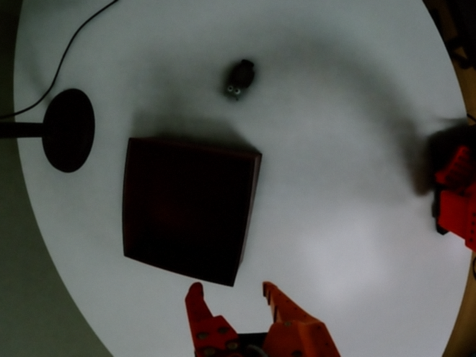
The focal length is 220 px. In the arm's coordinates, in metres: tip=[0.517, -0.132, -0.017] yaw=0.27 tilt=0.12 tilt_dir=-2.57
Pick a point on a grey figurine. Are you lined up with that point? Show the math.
Grey figurine: pixel (242, 76)
Going straight down, the gripper lands at: (251, 245)
Offset right in the image ~ -0.009 m
Offset up in the image ~ 0.174 m
Image right, in the arm's axes = (cos(yaw), sin(yaw)) = (cos(0.27), sin(0.27)) = (0.964, 0.267)
Image up, in the arm's axes = (-sin(yaw), cos(yaw)) = (-0.267, 0.964)
Move = offset right * image right + offset up * image up = -0.009 * (0.964, 0.267) + 0.174 * (-0.267, 0.964) = (-0.055, 0.165) m
Target = tip + move = (0.517, -0.132) + (-0.055, 0.165) = (0.462, 0.033) m
Distance to move = sqrt((-0.055)**2 + 0.165**2) = 0.174 m
Lined up (within 0.02 m)? 0.174 >= 0.02, so no
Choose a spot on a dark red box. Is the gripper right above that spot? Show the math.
Dark red box: pixel (206, 232)
Going straight down, the gripper lands at: (251, 245)
Offset right in the image ~ -0.049 m
Offset up in the image ~ 0.014 m
Image right, in the arm's axes = (cos(yaw), sin(yaw)) = (cos(0.27), sin(0.27)) = (0.964, 0.267)
Image up, in the arm's axes = (-sin(yaw), cos(yaw)) = (-0.267, 0.964)
Move = offset right * image right + offset up * image up = -0.049 * (0.964, 0.267) + 0.014 * (-0.267, 0.964) = (-0.051, 0.000) m
Target = tip + move = (0.517, -0.132) + (-0.051, 0.000) = (0.466, -0.132) m
Distance to move = sqrt((-0.051)**2 + 0.000**2) = 0.051 m
Lined up (within 0.02 m)? 0.051 >= 0.02, so no
